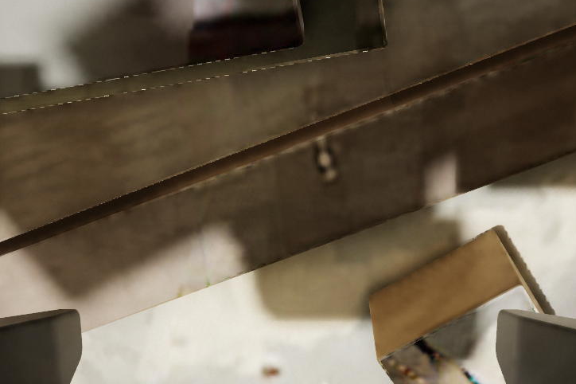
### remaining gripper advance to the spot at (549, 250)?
103 millimetres

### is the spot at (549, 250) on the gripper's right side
Yes

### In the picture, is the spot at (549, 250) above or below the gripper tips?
Above

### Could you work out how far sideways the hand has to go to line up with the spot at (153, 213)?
Left 43 millimetres

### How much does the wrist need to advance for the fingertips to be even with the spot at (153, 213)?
73 millimetres

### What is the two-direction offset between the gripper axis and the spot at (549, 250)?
Right 90 millimetres, then down 22 millimetres

